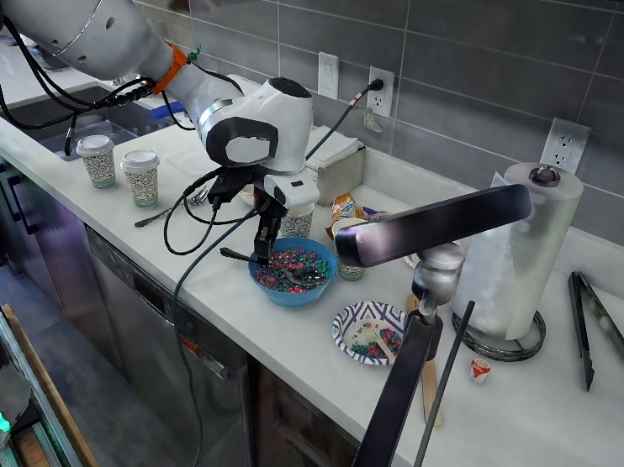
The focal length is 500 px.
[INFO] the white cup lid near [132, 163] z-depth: 1.180 m
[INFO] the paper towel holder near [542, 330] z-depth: 0.932 m
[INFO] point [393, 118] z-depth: 1.239 m
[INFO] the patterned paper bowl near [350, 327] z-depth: 0.944 m
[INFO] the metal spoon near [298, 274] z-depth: 1.020 m
